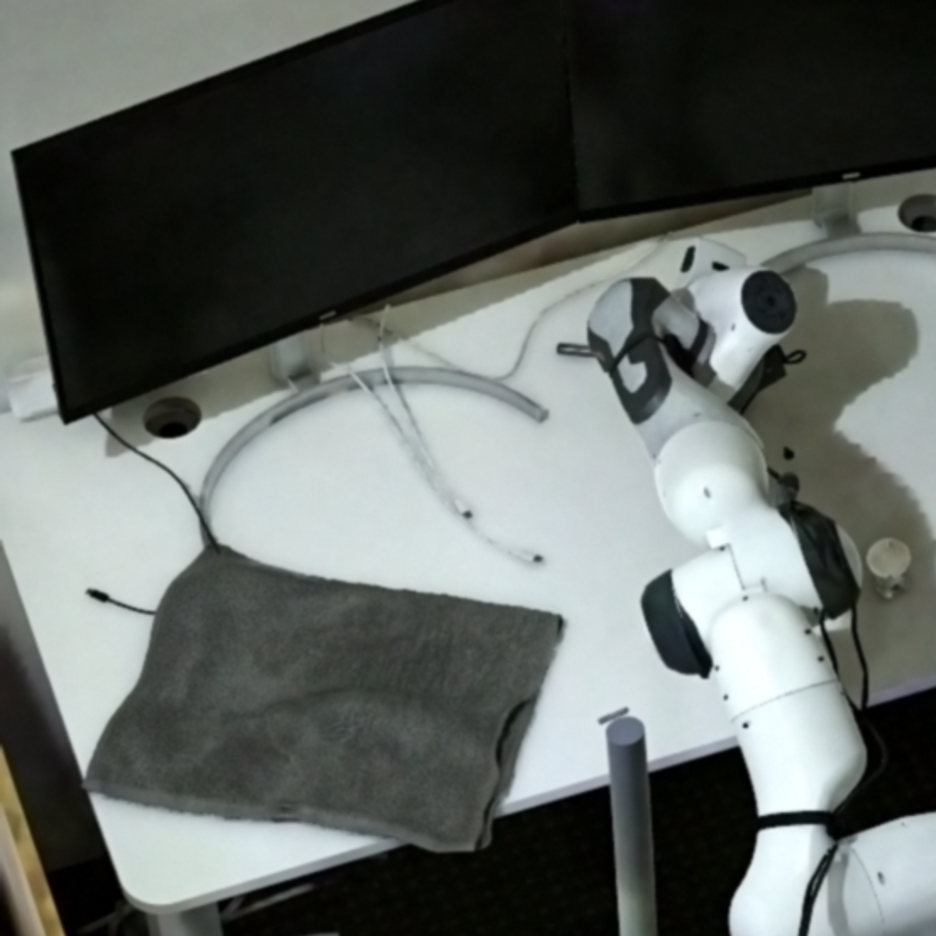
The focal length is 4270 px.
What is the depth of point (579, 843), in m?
5.475
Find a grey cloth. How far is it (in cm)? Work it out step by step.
Position in the image: (391, 730)
Edges: (142, 665), (521, 743)
Size in pixels = √((521 − 142)² + (743 − 665)²) = 387 px
Real size ≈ 40.9 cm
Distance = focal length × real size / size in pixels = 4270 × 40.9 / 387 = 451.3 cm
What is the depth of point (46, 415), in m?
4.738
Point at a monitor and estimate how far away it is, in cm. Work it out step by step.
Position in the image: (464, 149)
Edges: (49, 358), (571, 164)
Size in pixels = √((571 − 49)² + (358 − 164)²) = 557 px
Real size ≈ 60.6 cm
Distance = focal length × real size / size in pixels = 4270 × 60.6 / 557 = 464.6 cm
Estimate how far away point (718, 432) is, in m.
4.180
